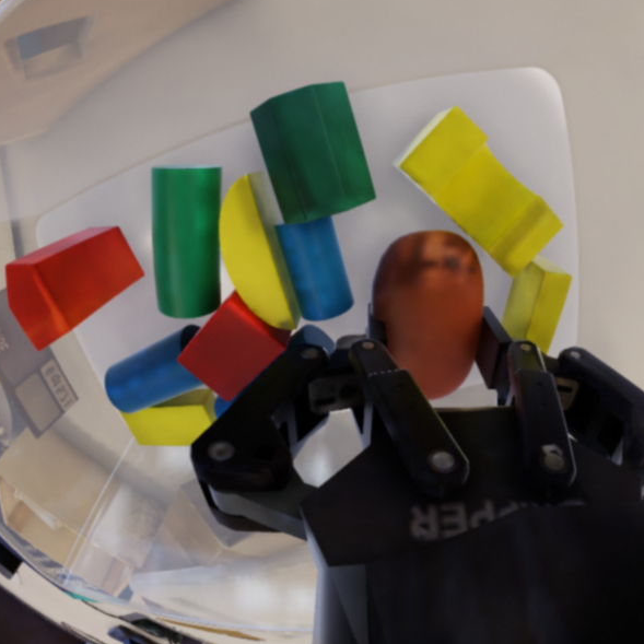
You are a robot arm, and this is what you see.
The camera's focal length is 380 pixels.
Q: Between the red block at (235, 362) and the dark green block at (314, 115), which is at greater depth?
A: the red block
Q: Between the reddish-brown oval toy at (420, 322) and point (570, 604), which is at greater depth?
A: the reddish-brown oval toy at (420, 322)
Q: Between the blue cylinder at (143, 382) and point (174, 214), which is at greater depth?
A: the blue cylinder at (143, 382)
Q: Between point (445, 618) and the green cylinder at (179, 217), which is at greater depth?
A: the green cylinder at (179, 217)
Q: Between point (431, 486) and the half round yellow block at (258, 261), which is at greater depth?
A: the half round yellow block at (258, 261)
Q: Between the yellow arch at (457, 182) and point (297, 488), which is at greater depth?
A: the yellow arch at (457, 182)
Q: Estimate the distance that separates the reddish-brown oval toy at (420, 322) and the dark green block at (314, 115). In cm, please. Roughly is fine.
A: 9cm
Q: the depth at point (282, 347) (cm)? Roughly is fine.
A: 15cm
